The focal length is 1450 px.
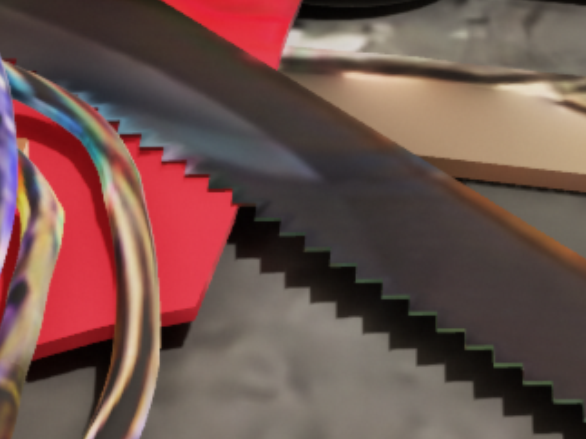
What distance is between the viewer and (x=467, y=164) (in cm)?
36.4

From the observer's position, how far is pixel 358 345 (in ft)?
1.055

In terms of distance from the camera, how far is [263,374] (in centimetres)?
31.2

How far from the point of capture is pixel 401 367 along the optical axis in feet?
1.043

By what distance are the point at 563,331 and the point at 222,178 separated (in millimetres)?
84

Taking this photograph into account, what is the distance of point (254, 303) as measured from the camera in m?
0.328

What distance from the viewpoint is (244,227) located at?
0.347 m

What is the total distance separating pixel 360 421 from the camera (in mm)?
305

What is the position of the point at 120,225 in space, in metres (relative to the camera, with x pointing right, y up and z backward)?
(-0.038, -0.001, -0.317)

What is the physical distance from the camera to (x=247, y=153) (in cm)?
34.8

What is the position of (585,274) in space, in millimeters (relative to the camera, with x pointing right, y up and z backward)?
(65, -12, -333)

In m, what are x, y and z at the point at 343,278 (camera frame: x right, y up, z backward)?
(0.011, -0.013, -0.337)

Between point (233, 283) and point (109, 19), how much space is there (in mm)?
91

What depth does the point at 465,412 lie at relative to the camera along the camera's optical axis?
1.016ft
